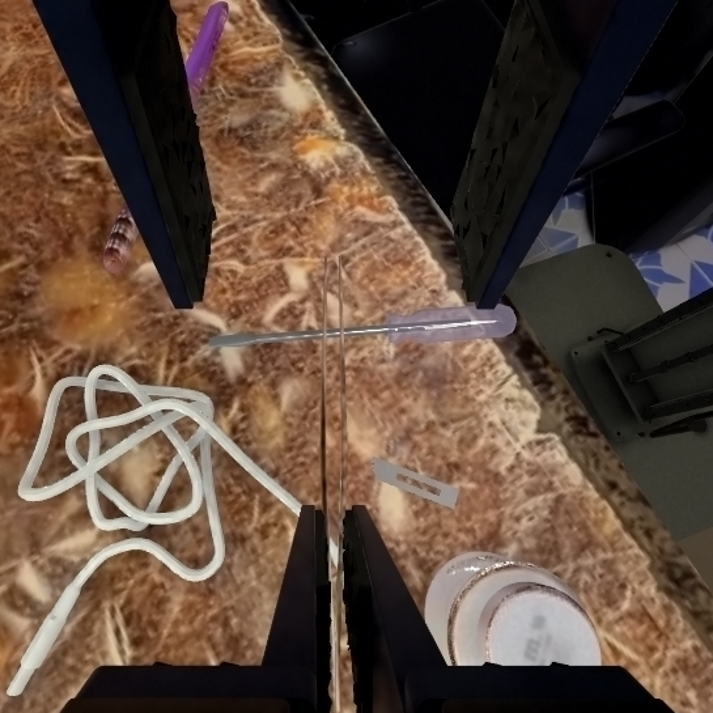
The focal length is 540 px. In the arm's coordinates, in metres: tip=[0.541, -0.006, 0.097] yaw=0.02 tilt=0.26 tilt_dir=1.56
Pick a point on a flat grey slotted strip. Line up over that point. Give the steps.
Flat grey slotted strip: pixel (381, 469)
Going straight down, the gripper lands at: (324, 534)
Offset right in the image ≈ 0.027 m
Offset up in the image ≈ 0.027 m
Image right, in the arm's axes = (cos(yaw), sin(yaw)) = (cos(0.02), sin(0.02)) = (1.000, 0.020)
Image up, in the arm's axes = (-sin(yaw), cos(yaw)) = (-0.020, 1.000)
Move = offset right × image right + offset up × image up = 0.027 × (1.000, 0.020) + 0.027 × (-0.020, 1.000) = (0.026, 0.028) m
Goal = tip + move = (0.541, -0.006) + (0.026, 0.028) = (0.567, 0.022) m
Length of the move = √(0.026² + 0.028²) = 0.038 m
Lined up to begin with (within 0.02 m)? 0.038 ≥ 0.02, so no
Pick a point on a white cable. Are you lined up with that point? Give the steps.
White cable: pixel (204, 406)
Going straight down, the gripper lands at: (324, 534)
Offset right in the image ≈ -0.052 m
Offset up in the image ≈ 0.053 m
Image right, in the arm's axes = (cos(yaw), sin(yaw)) = (cos(0.02), sin(0.02)) = (1.000, 0.020)
Image up, in the arm's axes = (-sin(yaw), cos(yaw)) = (-0.020, 1.000)
Move = offset right × image right + offset up × image up = -0.052 × (1.000, 0.020) + 0.053 × (-0.020, 1.000) = (-0.053, 0.052) m
Goal = tip + move = (0.541, -0.006) + (-0.053, 0.052) = (0.488, 0.046) m
Length of the move = √((-0.053)² + 0.052²) = 0.074 m
Lined up (within 0.02 m)? 0.074 ≥ 0.02, so no
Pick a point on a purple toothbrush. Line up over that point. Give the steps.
Purple toothbrush: pixel (217, 18)
Going straight down, the gripper lands at: (324, 534)
Offset right in the image ≈ -0.061 m
Offset up in the image ≈ 0.288 m
Image right, in the arm's axes = (cos(yaw), sin(yaw)) = (cos(0.02), sin(0.02)) = (1.000, 0.020)
Image up, in the arm's axes = (-sin(yaw), cos(yaw)) = (-0.020, 1.000)
Move = offset right × image right + offset up × image up = -0.061 × (1.000, 0.020) + 0.288 × (-0.020, 1.000) = (-0.067, 0.287) m
Goal = tip + move = (0.541, -0.006) + (-0.067, 0.287) = (0.474, 0.281) m
Length of the move = √((-0.067)² + 0.287²) = 0.295 m
Lined up to begin with (within 0.02 m)? 0.295 ≥ 0.02, so no
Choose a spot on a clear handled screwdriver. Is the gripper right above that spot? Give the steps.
Clear handled screwdriver: pixel (472, 318)
Going straight down, the gripper lands at: (324, 534)
Offset right in the image ≈ 0.072 m
Offset up in the image ≈ 0.096 m
Image right, in the arm's axes = (cos(yaw), sin(yaw)) = (cos(0.02), sin(0.02)) = (1.000, 0.020)
Image up, in the arm's axes = (-sin(yaw), cos(yaw)) = (-0.020, 1.000)
Move = offset right × image right + offset up × image up = 0.072 × (1.000, 0.020) + 0.096 × (-0.020, 1.000) = (0.070, 0.097) m
Goal = tip + move = (0.541, -0.006) + (0.070, 0.097) = (0.611, 0.091) m
Length of the move = √(0.070² + 0.097²) = 0.120 m
Lined up (within 0.02 m)? 0.120 ≥ 0.02, so no
